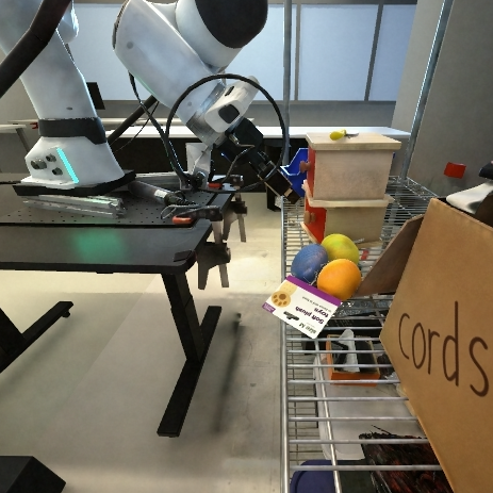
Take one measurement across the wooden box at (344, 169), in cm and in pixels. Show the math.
Physical span ≈ 16.6 cm
Edges: (299, 169), (390, 169)
Span in the image = 390 − 299 = 91 px
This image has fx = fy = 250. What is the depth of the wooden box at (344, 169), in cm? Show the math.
Distance = focal length × physical span / span in the image = 250 × 16.6 / 91 = 45.6 cm
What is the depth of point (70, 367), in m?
1.079
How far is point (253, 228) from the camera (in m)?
2.259
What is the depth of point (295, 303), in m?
0.377
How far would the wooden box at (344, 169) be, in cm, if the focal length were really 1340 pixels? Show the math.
Distance = focal length × physical span / span in the image = 1340 × 16.6 / 91 = 244.4 cm
